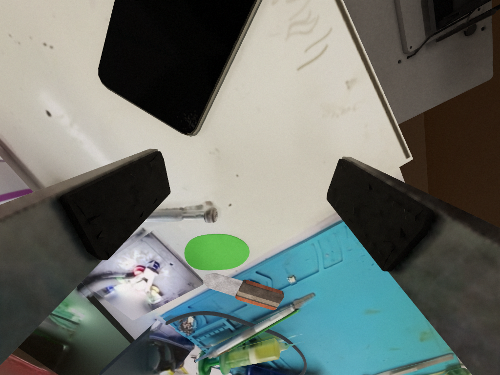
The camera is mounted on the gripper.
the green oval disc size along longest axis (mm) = 72
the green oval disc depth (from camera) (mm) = 167
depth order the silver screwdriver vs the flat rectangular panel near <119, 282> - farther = flat rectangular panel
